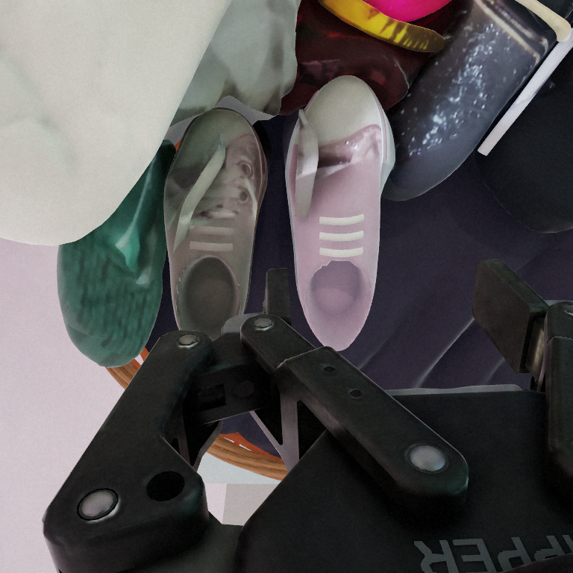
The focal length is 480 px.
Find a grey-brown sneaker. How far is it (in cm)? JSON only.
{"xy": [227, 193], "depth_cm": 25.1}
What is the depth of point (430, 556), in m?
0.064
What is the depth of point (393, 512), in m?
0.071
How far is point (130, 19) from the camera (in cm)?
16.5
